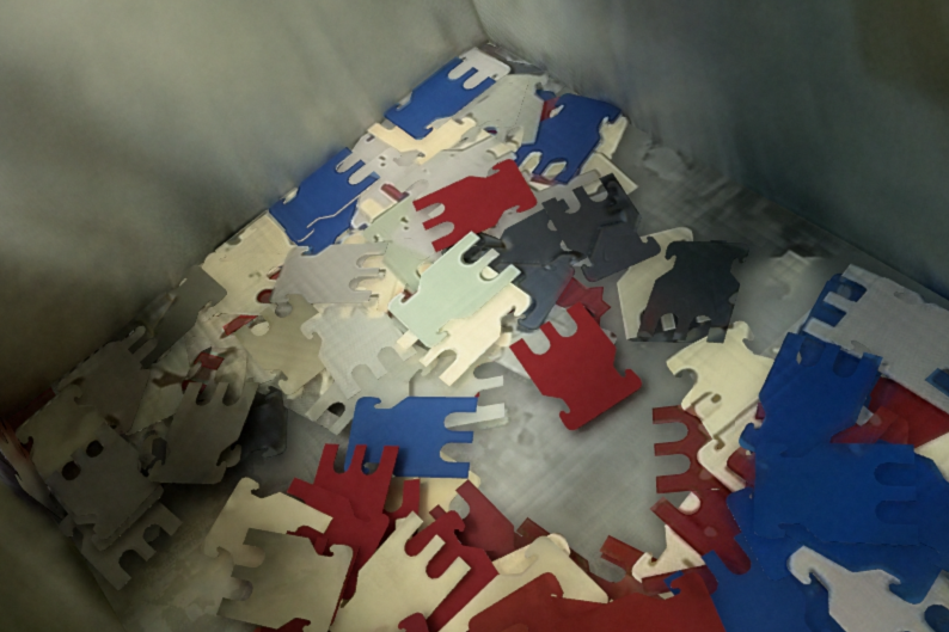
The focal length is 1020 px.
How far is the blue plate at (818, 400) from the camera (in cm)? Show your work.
Actual size ≈ 5.5 cm
Edge pixels: (763, 382), (856, 421)
Size in pixels = sqrt((856 - 763)^2 + (421 - 382)^2) = 101 px
Distance = focal length * actual size / size in pixels = 1020 * 5.5 / 101 = 55.5 cm
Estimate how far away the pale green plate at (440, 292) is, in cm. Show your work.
Actual size ≈ 8.0 cm
Edge pixels: (407, 328), (495, 251)
Size in pixels = sqrt((495 - 407)^2 + (328 - 251)^2) = 117 px
Distance = focal length * actual size / size in pixels = 1020 * 8.0 / 117 = 69.7 cm
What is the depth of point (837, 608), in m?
0.504
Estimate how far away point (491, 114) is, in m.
0.786
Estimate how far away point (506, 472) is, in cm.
62.0
